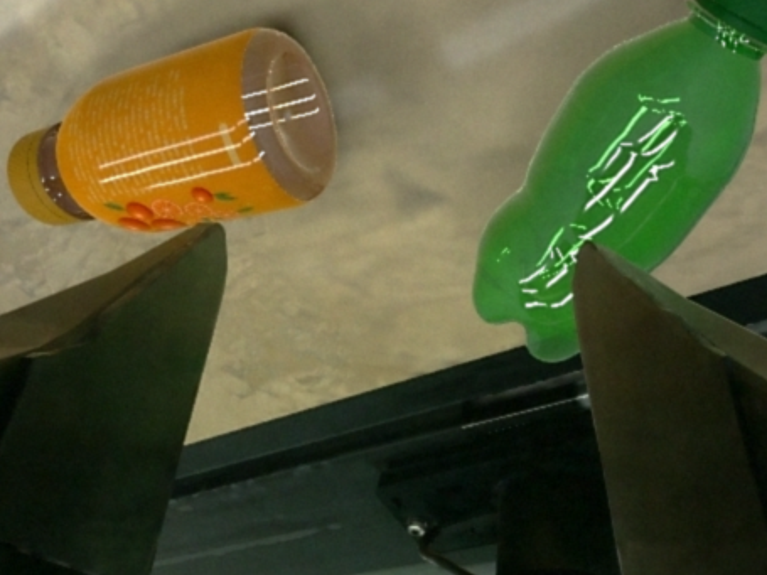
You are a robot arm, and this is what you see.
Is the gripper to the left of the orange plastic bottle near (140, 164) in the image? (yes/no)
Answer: no
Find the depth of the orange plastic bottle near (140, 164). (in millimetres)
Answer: 218 mm
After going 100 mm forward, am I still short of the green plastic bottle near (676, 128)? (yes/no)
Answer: no
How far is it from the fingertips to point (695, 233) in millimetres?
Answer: 179 mm
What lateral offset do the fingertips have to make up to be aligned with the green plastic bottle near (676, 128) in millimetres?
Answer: 78 mm right
